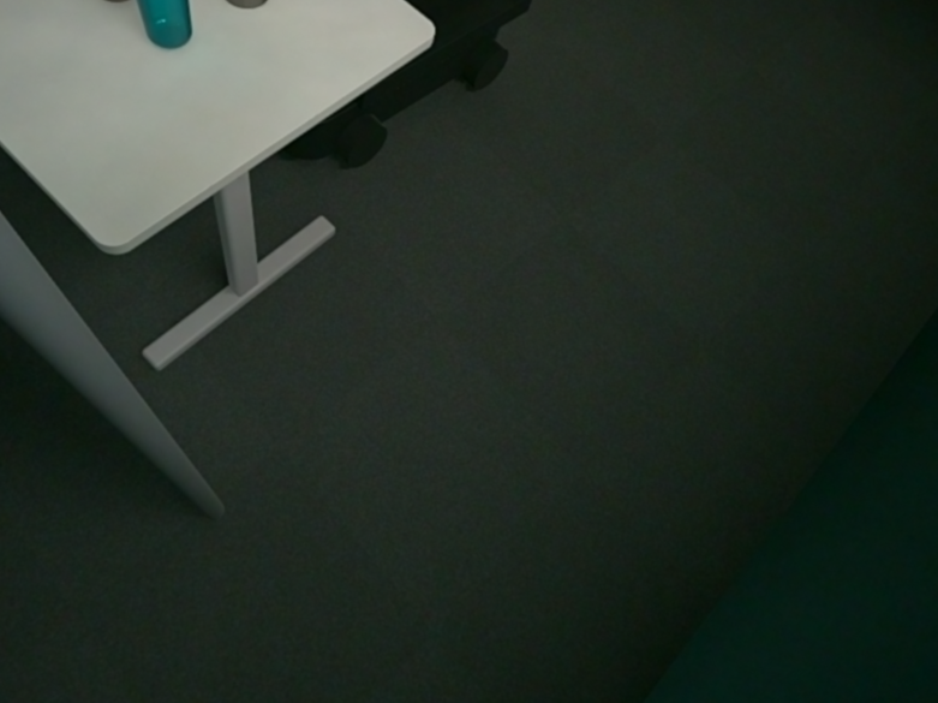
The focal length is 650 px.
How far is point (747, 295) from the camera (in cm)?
179.9
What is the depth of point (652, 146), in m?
1.985
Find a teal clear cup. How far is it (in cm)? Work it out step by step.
Pixel: (160, 11)
Edge pixels: (139, 10), (189, 4)
Size in pixels = sqrt((189 - 139)^2 + (10 - 4)^2) = 50 px
True size ≈ 6.4 cm
Depth = focal length * true size / size in pixels = 650 * 6.4 / 50 = 83.2 cm
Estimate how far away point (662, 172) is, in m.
1.945
